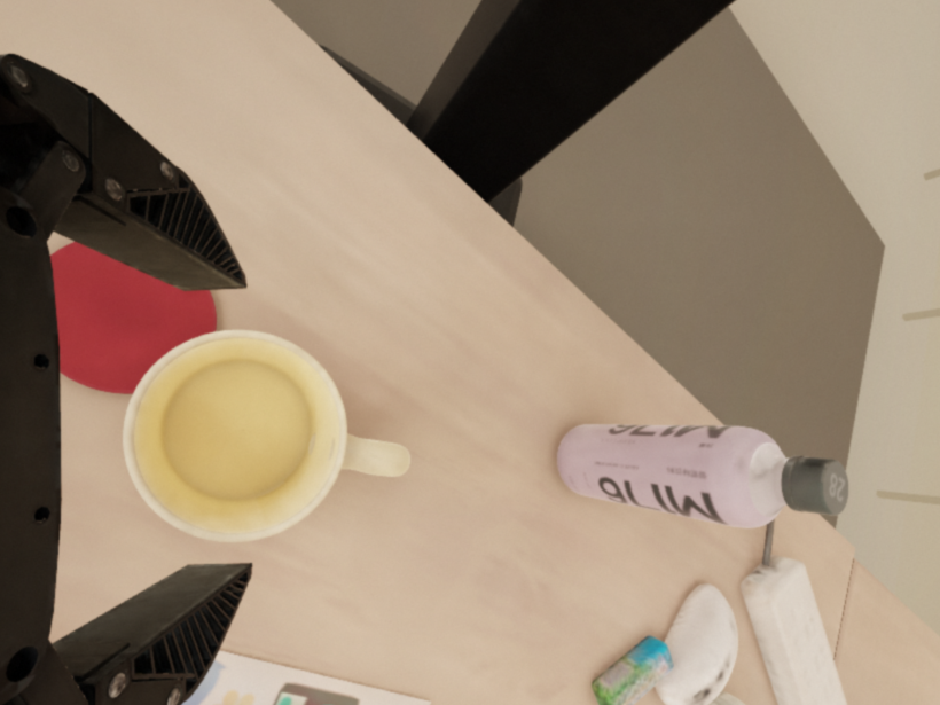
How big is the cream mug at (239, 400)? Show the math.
True span ≈ 9.2 cm
Opposite edges: (207, 333), (297, 522)
Span in the image = √((297 − 207)² + (522 − 333)²) = 209 px
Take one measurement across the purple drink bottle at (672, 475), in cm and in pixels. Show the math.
True span ≈ 6.0 cm
Opposite edges: (669, 513), (677, 425)
Span in the image = √((677 − 669)² + (513 − 425)²) = 88 px
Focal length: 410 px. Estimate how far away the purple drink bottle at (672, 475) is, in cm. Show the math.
Distance = focal length × true span ÷ span in the image = 410 × 6.0 ÷ 88 = 28.0 cm
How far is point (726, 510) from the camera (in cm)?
24.0
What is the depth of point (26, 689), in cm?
7.4
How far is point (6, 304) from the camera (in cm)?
6.1
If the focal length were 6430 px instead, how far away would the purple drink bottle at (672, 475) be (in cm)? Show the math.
Distance = focal length × true span ÷ span in the image = 6430 × 6.0 ÷ 88 = 438.4 cm
